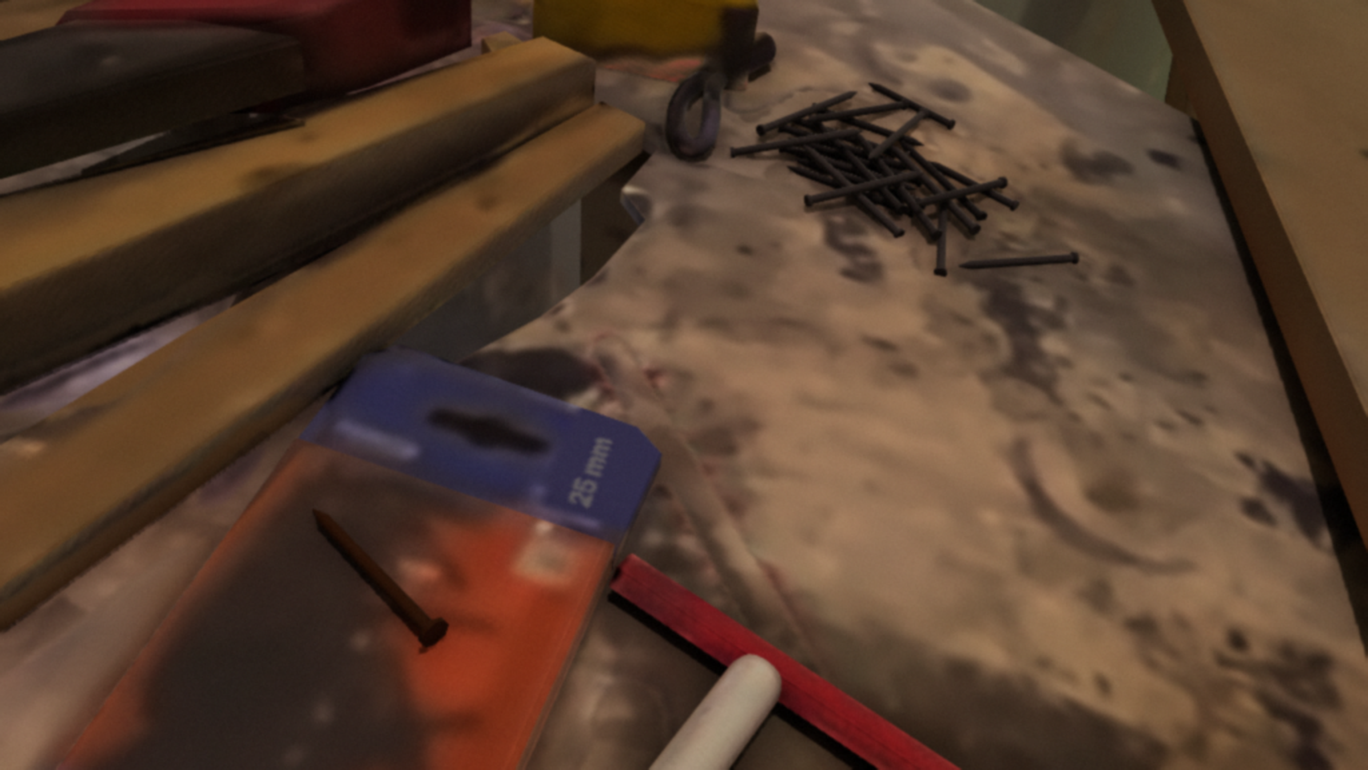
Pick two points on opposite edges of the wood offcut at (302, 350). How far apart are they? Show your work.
Actual size: about 2.7 cm
Edge pixels: (259, 291), (331, 389)
Size in pixels = sqrt((331 - 259)^2 + (389 - 291)^2) = 122 px
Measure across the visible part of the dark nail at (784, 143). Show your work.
Actual size: about 3.7 cm
Edge pixels: (730, 152), (862, 132)
Size in pixels = sqrt((862 - 730)^2 + (152 - 132)^2) = 134 px
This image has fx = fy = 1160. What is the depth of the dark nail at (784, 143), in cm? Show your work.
Depth = focal length * actual size / size in pixels = 1160 * 3.7 / 134 = 32.0 cm
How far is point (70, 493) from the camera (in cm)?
20.3
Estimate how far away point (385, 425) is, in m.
0.232
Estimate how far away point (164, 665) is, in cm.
18.4
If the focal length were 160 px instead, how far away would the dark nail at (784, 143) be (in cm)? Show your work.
Depth = focal length * actual size / size in pixels = 160 * 3.7 / 134 = 4.4 cm
